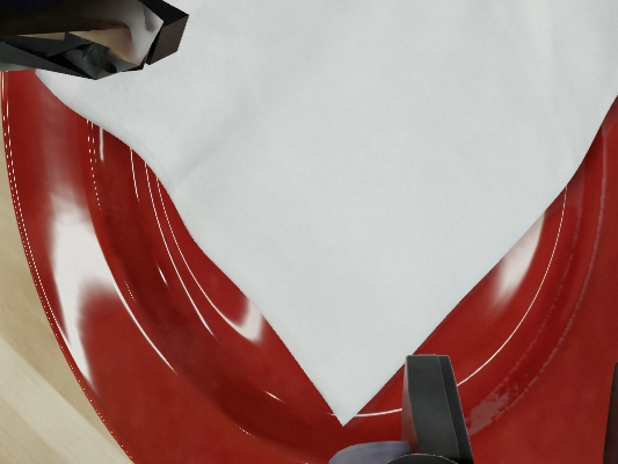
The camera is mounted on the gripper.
Tell me by how much the surface at (290, 439) is farther from the camera than the surface at (517, 289). (in metres) Answer in a sentence.
With the surface at (517, 289) set to zero depth, the surface at (290, 439) sits at 0.052 meters.
Depth estimate for the surface at (148, 56), please. (in metres) Answer in a sentence.
The distance from the camera to the surface at (148, 56) comes out to 0.083 meters.
What's the distance to the surface at (67, 284) from the camera position? (in metres) Answer in a sentence.
The surface at (67, 284) sits 0.364 meters from the camera.
For this photo, is the surface at (92, 191) or the surface at (605, 406) closer to the camera? Answer in a sentence.
Between the surface at (92, 191) and the surface at (605, 406), the one closer to the camera is the surface at (605, 406).
